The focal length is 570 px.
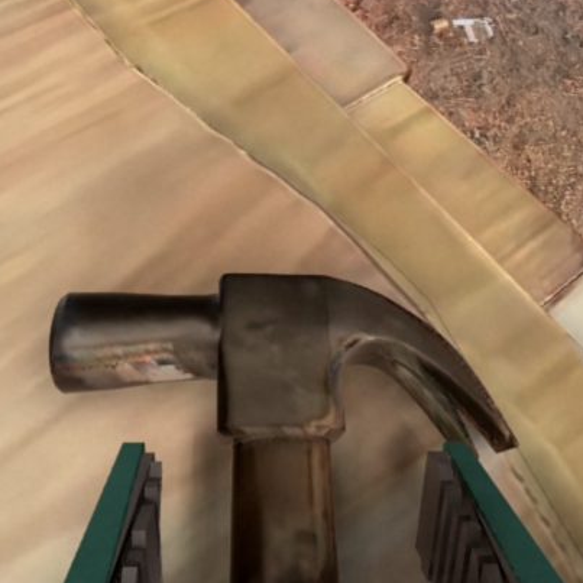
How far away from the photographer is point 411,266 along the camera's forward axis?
0.214m

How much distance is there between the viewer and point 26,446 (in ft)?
0.524

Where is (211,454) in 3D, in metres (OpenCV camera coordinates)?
(-0.024, 0.048, 0.167)

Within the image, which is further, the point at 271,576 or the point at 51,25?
the point at 51,25

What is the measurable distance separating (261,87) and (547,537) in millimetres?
191

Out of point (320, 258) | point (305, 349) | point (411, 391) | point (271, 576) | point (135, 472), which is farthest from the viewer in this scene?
point (320, 258)

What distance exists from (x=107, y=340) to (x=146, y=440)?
0.036 m

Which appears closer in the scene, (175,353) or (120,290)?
(175,353)

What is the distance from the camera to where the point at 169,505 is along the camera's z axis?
16.0 cm

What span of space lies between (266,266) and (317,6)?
0.158 meters

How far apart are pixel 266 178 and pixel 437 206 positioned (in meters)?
0.068

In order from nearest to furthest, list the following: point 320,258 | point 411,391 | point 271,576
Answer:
point 271,576, point 411,391, point 320,258

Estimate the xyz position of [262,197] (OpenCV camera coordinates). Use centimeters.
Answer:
(-1.1, -3.4, 20.7)

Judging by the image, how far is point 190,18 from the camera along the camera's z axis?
25.0 cm

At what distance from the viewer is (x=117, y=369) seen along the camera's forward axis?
0.492 ft

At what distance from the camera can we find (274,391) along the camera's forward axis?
14.8cm

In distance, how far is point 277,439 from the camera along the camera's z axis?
0.479 ft

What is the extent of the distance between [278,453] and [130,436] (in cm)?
4.9

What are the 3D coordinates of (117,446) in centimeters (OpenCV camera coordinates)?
(-5.1, 4.5, 16.4)

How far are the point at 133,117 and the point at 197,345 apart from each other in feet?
0.350

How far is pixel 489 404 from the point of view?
0.150 metres

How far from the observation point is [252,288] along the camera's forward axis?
0.158 m

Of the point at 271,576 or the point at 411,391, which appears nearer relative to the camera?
the point at 271,576
